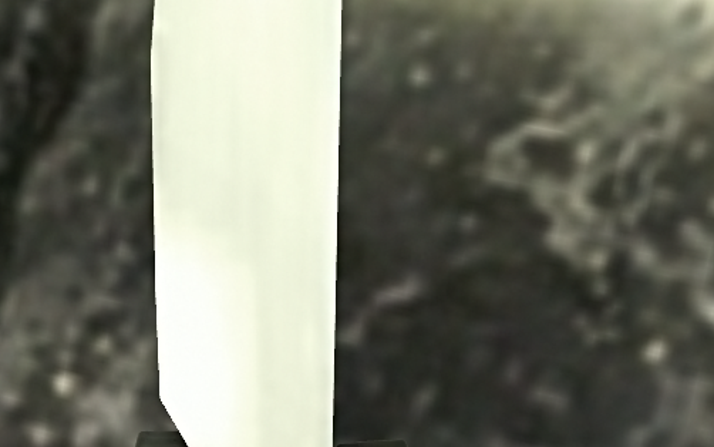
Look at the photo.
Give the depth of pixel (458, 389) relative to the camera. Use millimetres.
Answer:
roughly 190 mm
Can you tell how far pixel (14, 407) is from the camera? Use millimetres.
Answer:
roughly 199 mm
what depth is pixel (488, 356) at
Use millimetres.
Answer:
roughly 189 mm
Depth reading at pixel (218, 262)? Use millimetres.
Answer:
roughly 110 mm
